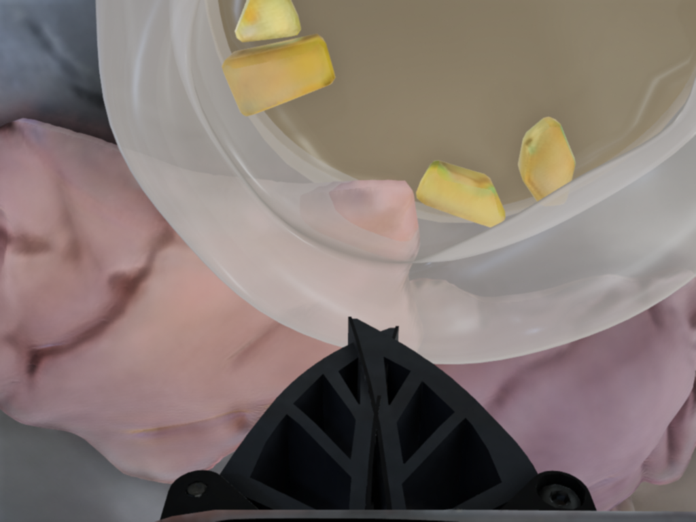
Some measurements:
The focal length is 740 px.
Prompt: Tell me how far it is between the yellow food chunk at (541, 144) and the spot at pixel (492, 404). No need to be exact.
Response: 0.08 m

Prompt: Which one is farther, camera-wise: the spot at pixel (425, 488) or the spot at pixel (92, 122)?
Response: The spot at pixel (92, 122)

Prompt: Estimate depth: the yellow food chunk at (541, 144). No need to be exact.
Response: 0.21 m

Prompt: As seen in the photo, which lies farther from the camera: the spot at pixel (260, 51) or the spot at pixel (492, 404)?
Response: The spot at pixel (492, 404)

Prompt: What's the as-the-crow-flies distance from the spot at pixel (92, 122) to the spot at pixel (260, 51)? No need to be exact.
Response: 0.06 m

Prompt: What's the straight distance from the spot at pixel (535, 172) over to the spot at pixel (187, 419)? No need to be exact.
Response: 0.13 m

